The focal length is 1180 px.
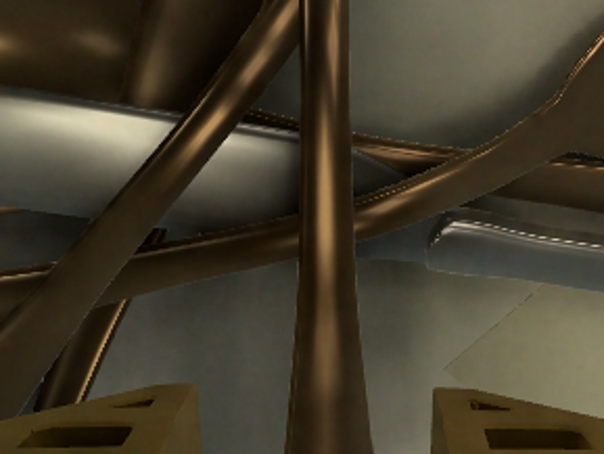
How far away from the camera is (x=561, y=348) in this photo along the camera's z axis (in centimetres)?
19.1

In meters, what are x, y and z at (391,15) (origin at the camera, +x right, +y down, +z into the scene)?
(0.013, -0.030, 0.166)

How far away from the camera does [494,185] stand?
16.0 cm

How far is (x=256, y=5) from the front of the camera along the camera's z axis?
0.152 metres

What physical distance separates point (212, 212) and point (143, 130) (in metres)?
0.015

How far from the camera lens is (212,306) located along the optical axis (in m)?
0.190

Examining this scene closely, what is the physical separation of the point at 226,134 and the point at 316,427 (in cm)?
4.6

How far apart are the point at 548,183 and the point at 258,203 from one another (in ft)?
0.136

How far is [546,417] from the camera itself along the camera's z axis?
0.132 metres

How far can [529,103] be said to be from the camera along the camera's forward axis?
0.562 feet

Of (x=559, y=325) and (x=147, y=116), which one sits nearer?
(x=147, y=116)

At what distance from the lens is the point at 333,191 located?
15.3 centimetres

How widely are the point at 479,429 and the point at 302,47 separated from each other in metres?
0.051

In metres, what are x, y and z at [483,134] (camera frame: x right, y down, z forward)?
(0.027, -0.014, 0.174)

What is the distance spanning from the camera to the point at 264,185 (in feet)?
0.525
